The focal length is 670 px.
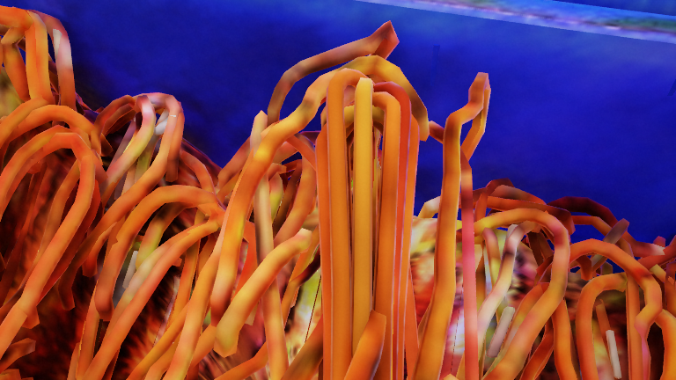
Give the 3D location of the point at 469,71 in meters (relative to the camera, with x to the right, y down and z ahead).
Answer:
(0.053, -0.048, 0.272)

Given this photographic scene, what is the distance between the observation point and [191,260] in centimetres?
25.9

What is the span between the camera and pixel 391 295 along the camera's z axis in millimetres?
157

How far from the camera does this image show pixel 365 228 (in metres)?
0.162

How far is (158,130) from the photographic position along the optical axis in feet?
0.891

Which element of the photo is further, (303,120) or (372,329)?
(303,120)

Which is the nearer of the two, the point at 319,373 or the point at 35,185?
the point at 319,373

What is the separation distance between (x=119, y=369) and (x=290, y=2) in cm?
15.3

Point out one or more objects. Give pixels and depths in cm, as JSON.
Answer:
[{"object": "orange strands", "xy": [257, 164], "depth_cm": 20.4}]

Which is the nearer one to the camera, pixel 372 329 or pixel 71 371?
pixel 372 329

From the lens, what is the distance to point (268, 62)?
0.955 feet

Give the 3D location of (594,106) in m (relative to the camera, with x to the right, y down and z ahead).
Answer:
(0.105, -0.034, 0.274)

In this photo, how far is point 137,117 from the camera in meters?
0.278

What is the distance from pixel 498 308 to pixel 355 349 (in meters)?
0.124

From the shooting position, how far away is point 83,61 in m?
0.315

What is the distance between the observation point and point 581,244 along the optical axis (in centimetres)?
27.0

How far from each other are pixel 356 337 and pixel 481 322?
103 mm

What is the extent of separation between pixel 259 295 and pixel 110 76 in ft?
0.610
